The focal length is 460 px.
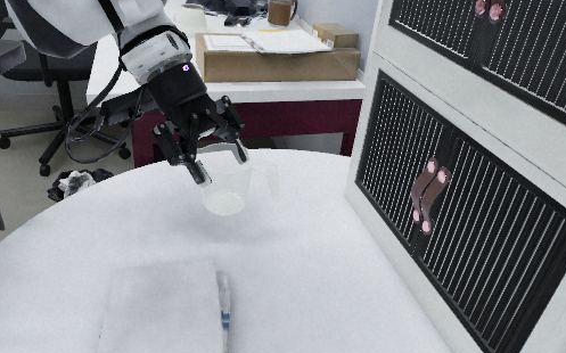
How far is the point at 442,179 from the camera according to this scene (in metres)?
0.547

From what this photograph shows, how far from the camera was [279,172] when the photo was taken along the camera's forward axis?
2.908 feet

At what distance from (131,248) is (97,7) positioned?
1.080ft

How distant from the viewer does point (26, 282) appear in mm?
593

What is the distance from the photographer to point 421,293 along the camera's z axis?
0.611 metres

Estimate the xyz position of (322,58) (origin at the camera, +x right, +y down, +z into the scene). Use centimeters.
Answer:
(11.2, -32.9, 127.8)

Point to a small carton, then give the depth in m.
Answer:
(338,35), 1.298 m

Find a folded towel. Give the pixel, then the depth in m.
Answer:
(148,330), 0.522 m

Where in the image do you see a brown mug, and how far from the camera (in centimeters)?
(276, 11), 176.1 centimeters

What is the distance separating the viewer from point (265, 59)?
1232 millimetres

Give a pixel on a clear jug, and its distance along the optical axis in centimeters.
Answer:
(228,195), 64.9 centimeters

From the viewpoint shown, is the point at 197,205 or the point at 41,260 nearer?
the point at 41,260

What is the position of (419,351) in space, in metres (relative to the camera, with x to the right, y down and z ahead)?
(0.168, 0.215, 0.554)

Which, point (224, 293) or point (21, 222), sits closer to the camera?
point (224, 293)

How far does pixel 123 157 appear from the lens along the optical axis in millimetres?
2298

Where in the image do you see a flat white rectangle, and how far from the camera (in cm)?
(270, 43), 124.2 cm

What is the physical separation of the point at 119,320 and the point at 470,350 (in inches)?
16.19

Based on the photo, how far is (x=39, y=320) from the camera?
54.5 cm

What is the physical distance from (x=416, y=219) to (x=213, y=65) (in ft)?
2.539

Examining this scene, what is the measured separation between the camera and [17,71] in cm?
191.8

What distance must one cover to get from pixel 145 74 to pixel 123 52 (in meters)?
0.039

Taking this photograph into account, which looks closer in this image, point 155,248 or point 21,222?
point 155,248

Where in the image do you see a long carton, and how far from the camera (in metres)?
[346, 67], 1.315 metres
